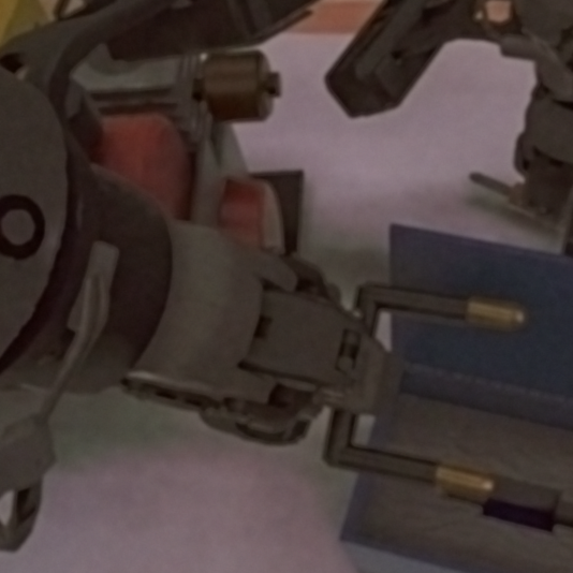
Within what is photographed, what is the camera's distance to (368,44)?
1.376ft

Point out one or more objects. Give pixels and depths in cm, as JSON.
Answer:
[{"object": "pipe", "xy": [428, 469], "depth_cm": 29.0}]

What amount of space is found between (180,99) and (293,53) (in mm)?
204

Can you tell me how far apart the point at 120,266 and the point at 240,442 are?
277mm

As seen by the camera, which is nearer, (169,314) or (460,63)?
(169,314)

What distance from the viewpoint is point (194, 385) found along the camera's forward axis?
233 millimetres

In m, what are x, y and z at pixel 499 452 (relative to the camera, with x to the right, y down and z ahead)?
(0.098, 0.077, 0.384)

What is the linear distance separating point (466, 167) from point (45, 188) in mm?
387

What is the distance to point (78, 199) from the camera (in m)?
0.19

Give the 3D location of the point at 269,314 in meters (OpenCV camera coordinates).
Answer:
(-0.004, 0.008, 0.227)

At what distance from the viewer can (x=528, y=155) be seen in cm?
40.6

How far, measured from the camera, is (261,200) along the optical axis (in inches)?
17.56

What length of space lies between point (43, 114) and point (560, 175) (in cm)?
27.4

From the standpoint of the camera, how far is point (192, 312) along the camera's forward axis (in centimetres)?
20.6

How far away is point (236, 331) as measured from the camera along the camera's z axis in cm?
21.1

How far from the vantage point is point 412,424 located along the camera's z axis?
1.307 ft

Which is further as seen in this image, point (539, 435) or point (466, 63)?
point (466, 63)

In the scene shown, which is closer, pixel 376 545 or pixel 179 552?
pixel 376 545
